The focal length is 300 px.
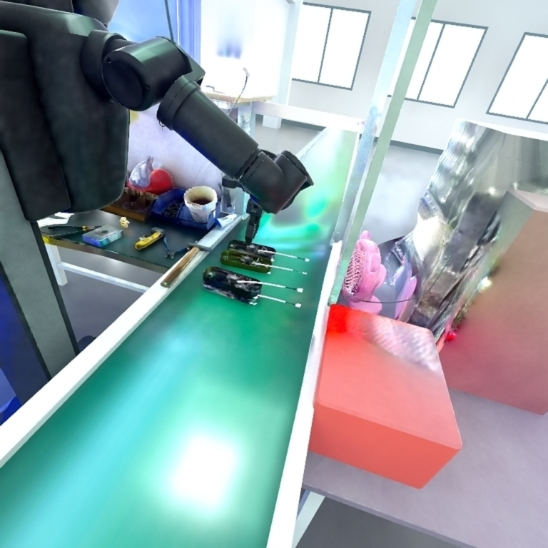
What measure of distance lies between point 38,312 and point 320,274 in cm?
81.0

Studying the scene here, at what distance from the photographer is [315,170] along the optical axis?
7.605 feet

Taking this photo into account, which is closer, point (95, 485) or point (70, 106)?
point (95, 485)

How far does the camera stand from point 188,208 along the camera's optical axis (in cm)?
125.9

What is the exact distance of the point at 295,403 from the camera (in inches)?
25.12

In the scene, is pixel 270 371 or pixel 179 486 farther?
pixel 270 371

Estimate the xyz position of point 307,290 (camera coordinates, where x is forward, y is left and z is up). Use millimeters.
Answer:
(989, -113, -54)

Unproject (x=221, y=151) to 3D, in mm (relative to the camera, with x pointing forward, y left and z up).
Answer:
(529, 94, 218)

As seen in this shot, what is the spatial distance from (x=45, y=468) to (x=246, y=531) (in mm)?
338

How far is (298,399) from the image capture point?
2.125ft

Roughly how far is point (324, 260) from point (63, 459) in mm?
941

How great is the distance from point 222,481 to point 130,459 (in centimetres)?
16.3

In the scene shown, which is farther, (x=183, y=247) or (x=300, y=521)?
(x=183, y=247)

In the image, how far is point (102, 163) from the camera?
0.587 m

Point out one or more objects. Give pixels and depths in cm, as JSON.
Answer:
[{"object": "white pot", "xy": [205, 192], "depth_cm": 126.3}, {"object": "black casing", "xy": [222, 291], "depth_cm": 89.0}]

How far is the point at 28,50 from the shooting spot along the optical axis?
17.81 inches

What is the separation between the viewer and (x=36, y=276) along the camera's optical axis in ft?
1.901

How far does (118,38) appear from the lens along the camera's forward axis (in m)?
0.492
